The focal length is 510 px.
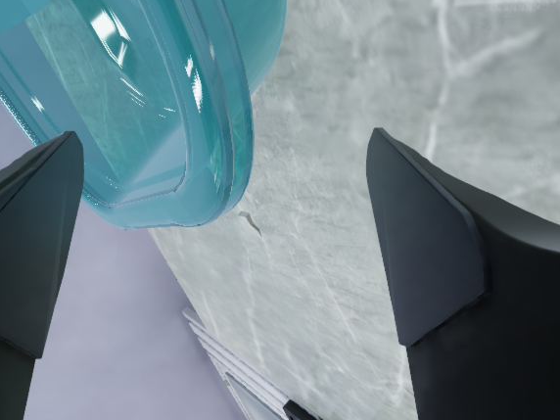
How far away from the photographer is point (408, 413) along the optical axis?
0.34 meters

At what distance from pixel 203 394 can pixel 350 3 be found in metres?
0.66

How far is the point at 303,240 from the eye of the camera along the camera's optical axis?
0.977 ft

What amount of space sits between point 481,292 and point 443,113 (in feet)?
0.31

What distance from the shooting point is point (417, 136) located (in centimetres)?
18.4

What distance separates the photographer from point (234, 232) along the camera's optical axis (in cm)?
36.7

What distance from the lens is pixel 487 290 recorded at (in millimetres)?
88

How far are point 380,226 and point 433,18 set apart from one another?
0.06m

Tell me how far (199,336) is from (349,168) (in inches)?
21.03

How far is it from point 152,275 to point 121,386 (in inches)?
5.51

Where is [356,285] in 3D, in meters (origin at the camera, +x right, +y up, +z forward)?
(0.040, -0.039, 0.286)

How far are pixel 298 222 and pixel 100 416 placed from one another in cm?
47.7

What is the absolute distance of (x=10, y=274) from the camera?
0.350 ft

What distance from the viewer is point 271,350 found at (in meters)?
0.48

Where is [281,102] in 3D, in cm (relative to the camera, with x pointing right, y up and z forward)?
(0.0, 4.9, 22.7)

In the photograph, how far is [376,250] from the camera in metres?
0.25

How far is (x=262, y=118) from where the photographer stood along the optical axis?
247 millimetres

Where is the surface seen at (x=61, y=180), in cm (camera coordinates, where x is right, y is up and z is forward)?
(-5.9, 0.8, 13.2)
